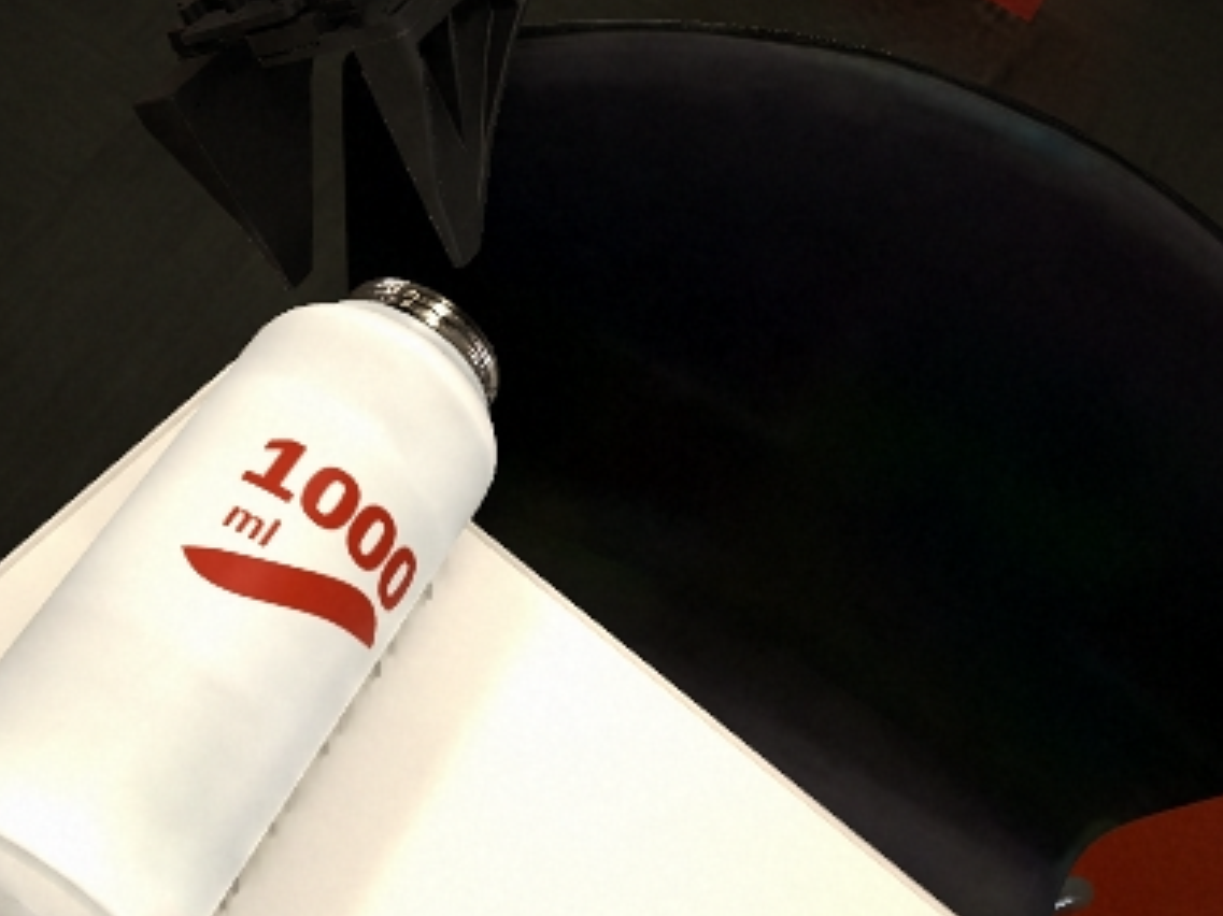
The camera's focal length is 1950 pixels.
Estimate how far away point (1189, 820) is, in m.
1.516
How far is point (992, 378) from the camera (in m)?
0.784
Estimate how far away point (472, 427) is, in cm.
60.0
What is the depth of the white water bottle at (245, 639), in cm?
56.0
